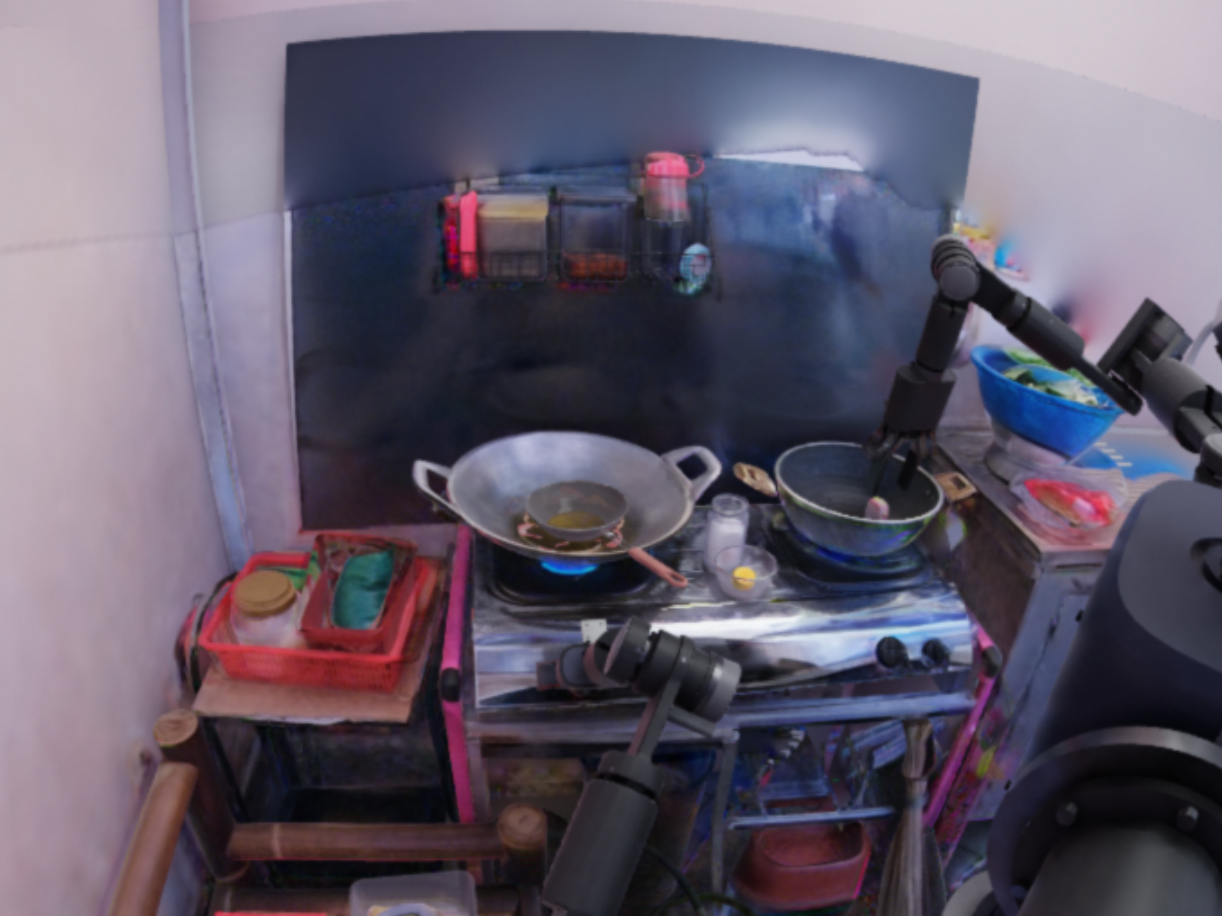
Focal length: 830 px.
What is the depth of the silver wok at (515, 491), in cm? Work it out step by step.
True span ≈ 37.9 cm
Edges: (412, 481), (694, 509)
Span in the image = √((694 - 412)² + (509 - 481)²) = 283 px
Distance = focal length · true span / span in the image = 830 · 37.9 / 283 = 111.2 cm
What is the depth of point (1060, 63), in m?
1.084
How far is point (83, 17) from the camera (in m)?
0.727
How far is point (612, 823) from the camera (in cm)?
58.6
